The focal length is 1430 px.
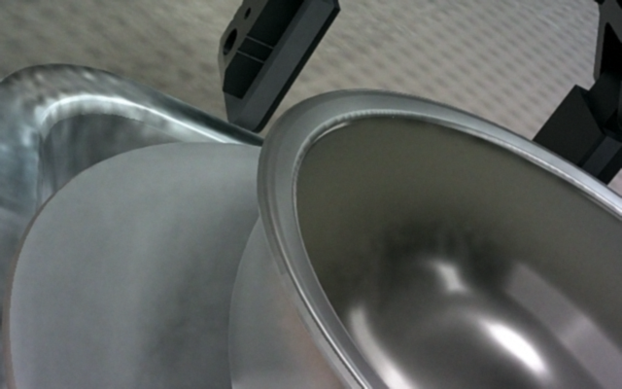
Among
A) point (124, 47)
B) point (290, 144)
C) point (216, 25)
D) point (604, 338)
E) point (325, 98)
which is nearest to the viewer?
point (290, 144)

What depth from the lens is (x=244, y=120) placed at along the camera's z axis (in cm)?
31.8

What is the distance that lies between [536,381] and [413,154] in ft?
0.200

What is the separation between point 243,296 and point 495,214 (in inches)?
3.55

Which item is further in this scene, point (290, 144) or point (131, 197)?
point (131, 197)

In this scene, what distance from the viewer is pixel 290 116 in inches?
10.19

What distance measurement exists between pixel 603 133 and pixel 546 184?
30 millimetres

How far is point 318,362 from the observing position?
219 millimetres

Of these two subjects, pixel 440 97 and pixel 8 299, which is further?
pixel 440 97

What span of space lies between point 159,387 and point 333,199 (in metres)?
0.054

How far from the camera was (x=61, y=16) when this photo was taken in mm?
372

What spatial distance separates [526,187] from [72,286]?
4.26 inches

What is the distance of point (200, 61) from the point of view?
0.395 m

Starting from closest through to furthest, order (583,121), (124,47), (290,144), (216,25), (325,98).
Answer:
1. (290,144)
2. (325,98)
3. (583,121)
4. (124,47)
5. (216,25)

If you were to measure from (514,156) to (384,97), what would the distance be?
0.036m

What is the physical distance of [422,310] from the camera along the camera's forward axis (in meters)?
0.315

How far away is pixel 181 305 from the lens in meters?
0.289

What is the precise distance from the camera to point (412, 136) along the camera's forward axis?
295 millimetres

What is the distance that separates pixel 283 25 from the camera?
1.015 ft

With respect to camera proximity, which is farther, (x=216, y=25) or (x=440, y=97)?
(x=440, y=97)

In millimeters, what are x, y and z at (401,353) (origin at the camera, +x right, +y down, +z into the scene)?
(20, 35, 311)

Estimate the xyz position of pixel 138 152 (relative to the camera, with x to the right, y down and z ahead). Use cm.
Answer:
(-3.5, -0.9, 29.2)

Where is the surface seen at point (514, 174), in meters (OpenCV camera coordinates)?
(0.044, -0.004, 0.310)
